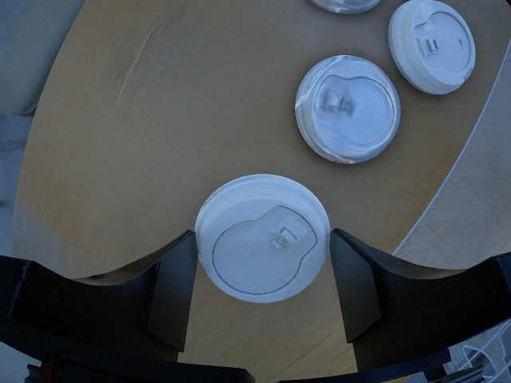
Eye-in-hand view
Prompt: right of the claw: the cup lid at 425,30?
Response: Yes.

Prompt: If the end effector travels 40 millimetres straight along where it's pointed, does it stop short of the cup lid at 425,30?
Response: Yes.

